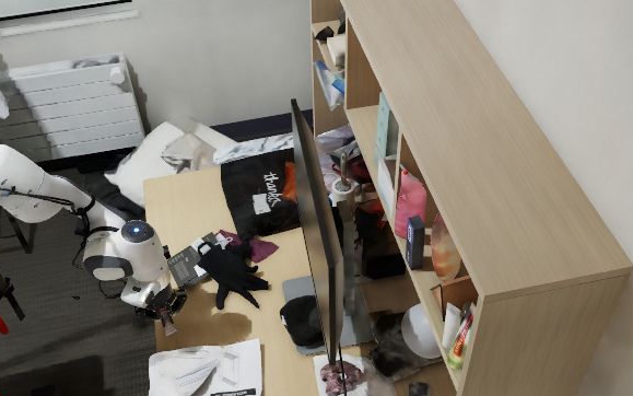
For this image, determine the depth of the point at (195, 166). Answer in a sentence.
It's about 2.88 m away.
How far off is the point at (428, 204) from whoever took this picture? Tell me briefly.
Maybe 1.48 m.
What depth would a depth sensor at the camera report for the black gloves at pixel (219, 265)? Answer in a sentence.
It's 2.02 m away.
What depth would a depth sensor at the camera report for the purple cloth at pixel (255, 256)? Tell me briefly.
Maybe 2.10 m.
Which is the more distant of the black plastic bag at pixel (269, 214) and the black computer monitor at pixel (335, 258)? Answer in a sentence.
The black plastic bag is the more distant one.
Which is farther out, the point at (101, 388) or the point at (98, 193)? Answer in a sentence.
The more distant is the point at (98, 193).
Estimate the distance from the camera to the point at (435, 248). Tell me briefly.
Maybe 1.36 m.
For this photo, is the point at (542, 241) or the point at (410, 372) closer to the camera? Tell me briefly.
The point at (542, 241), by the look of it.
